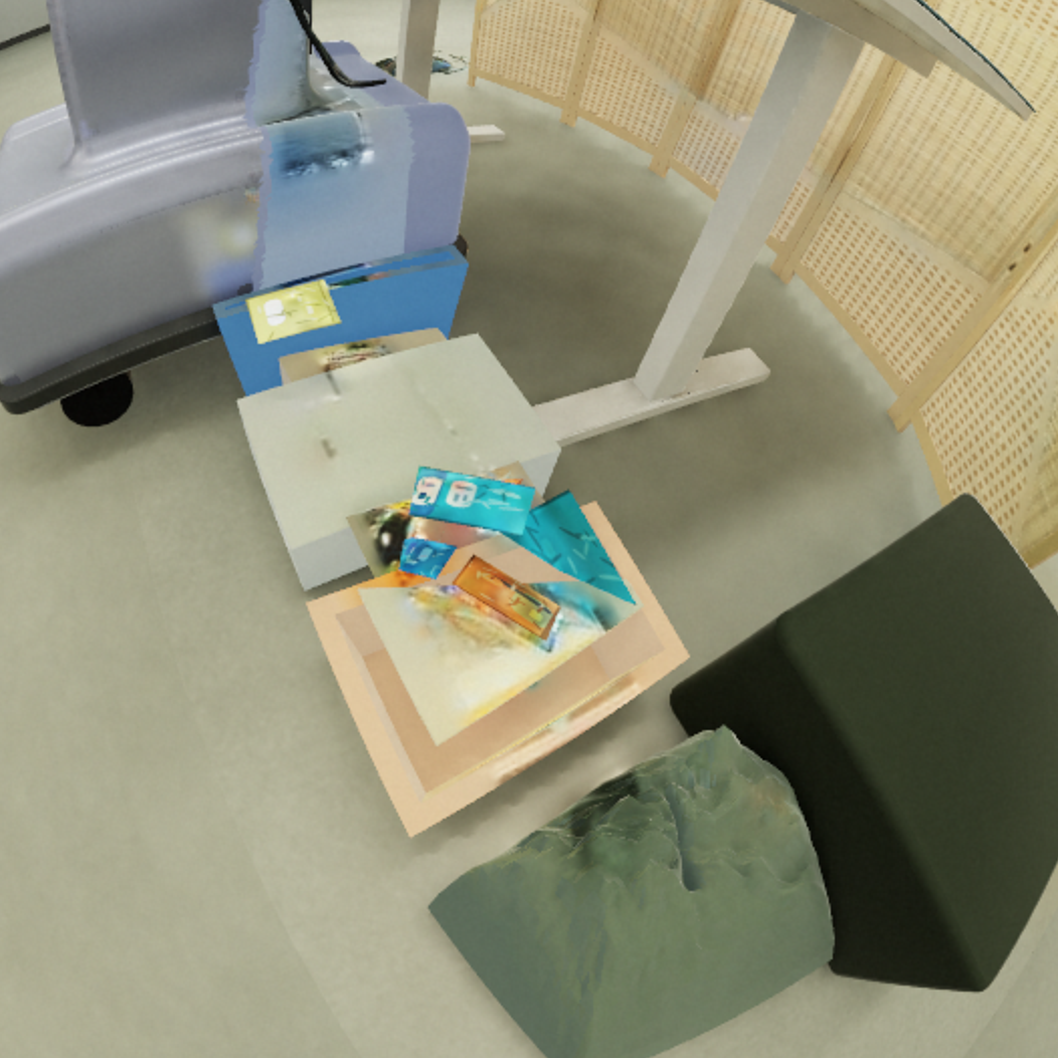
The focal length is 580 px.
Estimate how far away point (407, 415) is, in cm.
70.7
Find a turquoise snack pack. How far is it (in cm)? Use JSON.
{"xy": [515, 499], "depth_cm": 57.9}
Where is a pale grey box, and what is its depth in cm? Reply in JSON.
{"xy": [371, 423], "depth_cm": 69.3}
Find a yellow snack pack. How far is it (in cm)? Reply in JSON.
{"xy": [264, 308], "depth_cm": 62.4}
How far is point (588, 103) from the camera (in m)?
1.444
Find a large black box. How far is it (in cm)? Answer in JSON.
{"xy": [956, 813], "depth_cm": 40.4}
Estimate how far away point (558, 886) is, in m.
0.434
